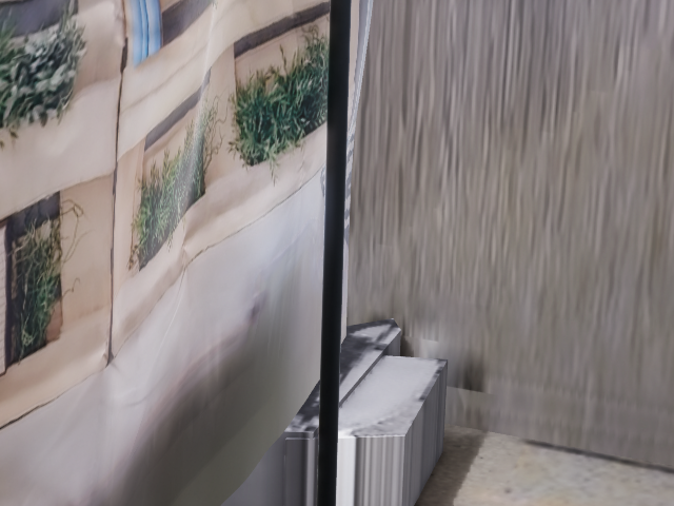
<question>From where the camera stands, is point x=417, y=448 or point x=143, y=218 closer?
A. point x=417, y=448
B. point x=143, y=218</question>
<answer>B.</answer>
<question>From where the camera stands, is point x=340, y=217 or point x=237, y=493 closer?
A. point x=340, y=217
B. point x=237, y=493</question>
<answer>A.</answer>
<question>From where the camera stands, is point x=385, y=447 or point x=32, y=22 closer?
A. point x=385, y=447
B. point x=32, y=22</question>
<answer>B.</answer>
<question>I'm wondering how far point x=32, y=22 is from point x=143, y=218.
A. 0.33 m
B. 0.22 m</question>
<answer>A.</answer>
